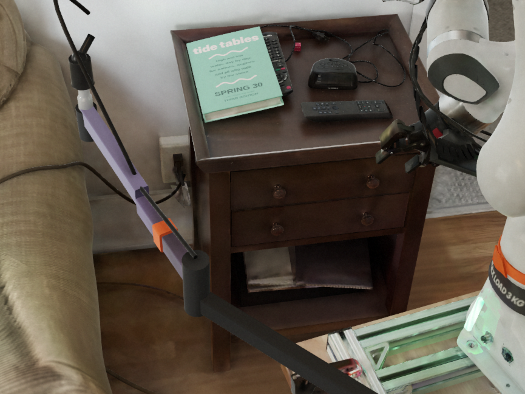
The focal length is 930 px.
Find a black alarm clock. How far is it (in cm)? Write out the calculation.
Position in the image: (338, 76)
Endpoints: (309, 74), (356, 74)
Size in pixels = 356 − 309 = 47 px
Physical size ≈ 9.5 cm
Distance from the camera = focal length × physical size ÷ size in pixels = 930 × 9.5 ÷ 47 = 188.0 cm
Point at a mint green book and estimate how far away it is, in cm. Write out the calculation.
Position in the image: (227, 58)
Endpoints: (195, 83), (272, 65)
Size in pixels = √((272 − 195)² + (83 − 65)²) = 79 px
Physical size ≈ 15.8 cm
Distance from the camera = focal length × physical size ÷ size in pixels = 930 × 15.8 ÷ 79 = 186.0 cm
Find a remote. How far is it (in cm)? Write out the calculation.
Position in the image: (337, 114)
Endpoints: (302, 112), (389, 109)
Size in pixels = √((389 − 302)² + (112 − 109)²) = 87 px
Physical size ≈ 17.6 cm
Distance from the camera = focal length × physical size ÷ size in pixels = 930 × 17.6 ÷ 87 = 188.1 cm
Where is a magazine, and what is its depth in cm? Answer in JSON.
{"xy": [290, 286], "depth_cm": 213.4}
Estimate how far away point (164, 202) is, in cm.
237.0
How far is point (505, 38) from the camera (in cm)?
324.9
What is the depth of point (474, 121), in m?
1.498
